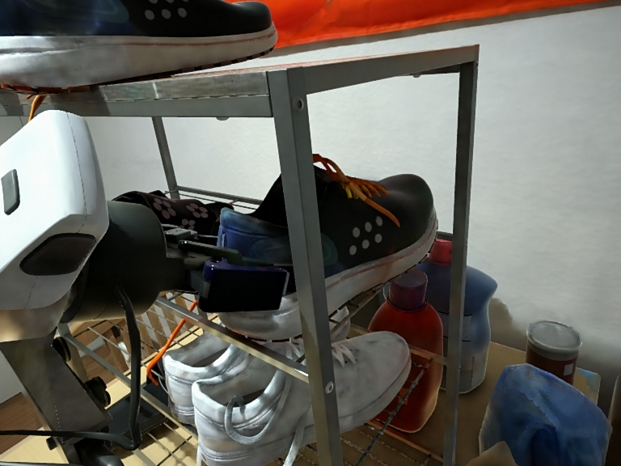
whats closer to the camera the white sneaker at (259, 436) or the metal shoe rack at (213, 93)
The metal shoe rack is the nearer one.
Could you figure out which of point (540, 100) and point (55, 298) is farther away?
Point (540, 100).
How far away does point (346, 51) sit from the point where this was shot?
I'd estimate 90.8 centimetres.
What's the camera's distance to point (101, 332)?
It's 104.5 centimetres away.
For this image, is point (304, 9) less than 51 centimetres away from the camera?
nope
Determine whether point (527, 264) is positioned at a distance of less than 200 centimetres from the camera.
yep
